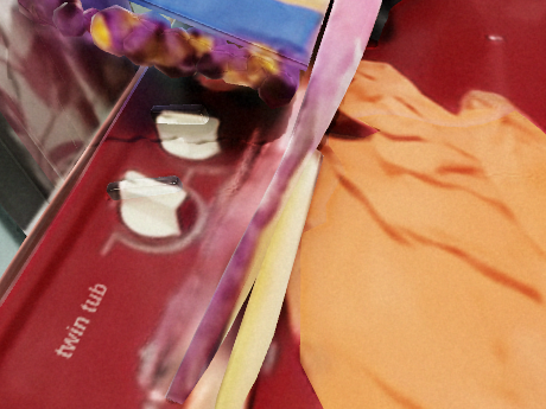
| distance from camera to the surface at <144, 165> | 37.8 centimetres |
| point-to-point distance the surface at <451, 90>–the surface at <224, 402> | 24.0 centimetres |
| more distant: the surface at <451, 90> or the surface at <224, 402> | The surface at <451, 90> |
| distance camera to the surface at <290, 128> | 37.1 centimetres |
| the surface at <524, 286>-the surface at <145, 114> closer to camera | The surface at <524, 286> |
